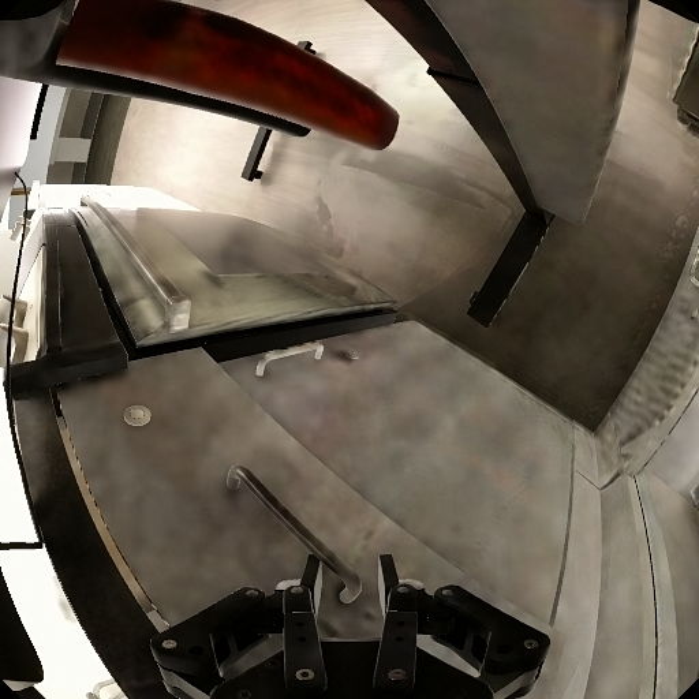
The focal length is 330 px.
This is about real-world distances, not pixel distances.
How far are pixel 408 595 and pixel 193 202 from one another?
1840 millimetres

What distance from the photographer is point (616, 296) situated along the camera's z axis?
572mm

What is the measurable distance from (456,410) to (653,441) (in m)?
0.299

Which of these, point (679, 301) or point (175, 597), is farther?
point (679, 301)

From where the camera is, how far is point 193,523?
164 millimetres

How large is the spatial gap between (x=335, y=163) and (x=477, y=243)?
1.755 ft

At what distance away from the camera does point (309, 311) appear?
46.2 centimetres

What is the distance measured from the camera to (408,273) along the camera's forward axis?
88.0 centimetres

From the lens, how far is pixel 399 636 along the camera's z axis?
79 mm

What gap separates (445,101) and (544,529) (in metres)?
0.976

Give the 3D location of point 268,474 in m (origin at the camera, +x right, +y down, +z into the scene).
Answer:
(-0.058, 0.090, 0.221)

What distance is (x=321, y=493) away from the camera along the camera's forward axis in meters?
0.222

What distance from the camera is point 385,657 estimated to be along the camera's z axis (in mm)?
69

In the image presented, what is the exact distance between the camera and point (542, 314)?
688 mm

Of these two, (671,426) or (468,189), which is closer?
(671,426)

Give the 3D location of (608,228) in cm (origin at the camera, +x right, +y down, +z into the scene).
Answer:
(58.6, -27.4, 55.3)

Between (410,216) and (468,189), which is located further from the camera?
(410,216)

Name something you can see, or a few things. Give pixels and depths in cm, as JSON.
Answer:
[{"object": "oven door", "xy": [190, 264], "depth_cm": 42.8}]
